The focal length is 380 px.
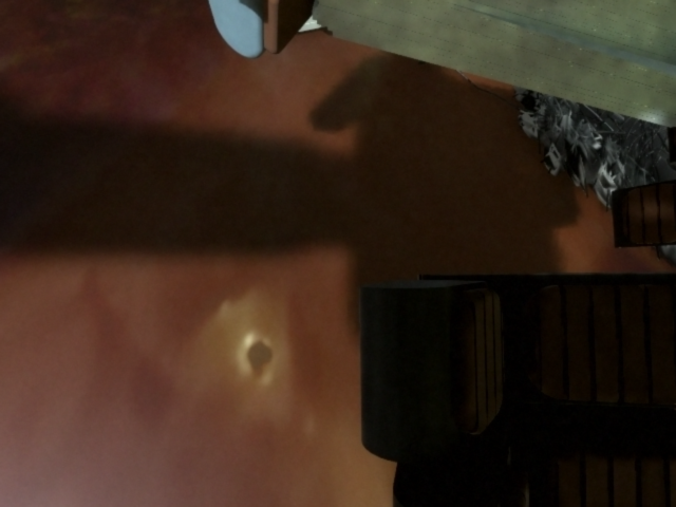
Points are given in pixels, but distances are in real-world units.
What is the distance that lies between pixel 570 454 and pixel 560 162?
236 millimetres

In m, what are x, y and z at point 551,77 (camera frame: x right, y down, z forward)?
(0.058, -0.048, 0.103)

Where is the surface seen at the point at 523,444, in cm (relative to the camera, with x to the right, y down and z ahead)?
(3.1, 3.2, 6.4)

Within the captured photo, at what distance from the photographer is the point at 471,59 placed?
0.319 ft

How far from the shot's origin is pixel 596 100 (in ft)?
0.361

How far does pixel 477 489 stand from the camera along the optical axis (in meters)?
0.043

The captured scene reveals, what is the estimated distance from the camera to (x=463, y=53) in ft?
0.314

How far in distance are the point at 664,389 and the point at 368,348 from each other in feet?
0.153

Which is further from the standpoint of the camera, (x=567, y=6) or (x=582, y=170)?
(x=582, y=170)

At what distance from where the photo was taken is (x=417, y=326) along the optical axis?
4.2 centimetres

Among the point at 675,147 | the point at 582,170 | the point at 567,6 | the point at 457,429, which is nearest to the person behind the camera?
the point at 457,429

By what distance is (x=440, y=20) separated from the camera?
88 millimetres

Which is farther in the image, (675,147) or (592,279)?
(675,147)

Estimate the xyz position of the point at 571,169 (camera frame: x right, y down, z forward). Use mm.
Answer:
(150, -54, 241)

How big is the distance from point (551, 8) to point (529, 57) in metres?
0.011

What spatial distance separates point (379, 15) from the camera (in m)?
0.087

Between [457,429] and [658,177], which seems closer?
[457,429]

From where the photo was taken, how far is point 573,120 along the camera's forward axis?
0.253 meters

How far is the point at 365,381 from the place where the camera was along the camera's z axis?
45mm

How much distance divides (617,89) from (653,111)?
0.018 m

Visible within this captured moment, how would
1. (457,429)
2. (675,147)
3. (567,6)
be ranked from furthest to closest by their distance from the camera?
(675,147) > (567,6) > (457,429)

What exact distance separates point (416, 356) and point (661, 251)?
0.940ft
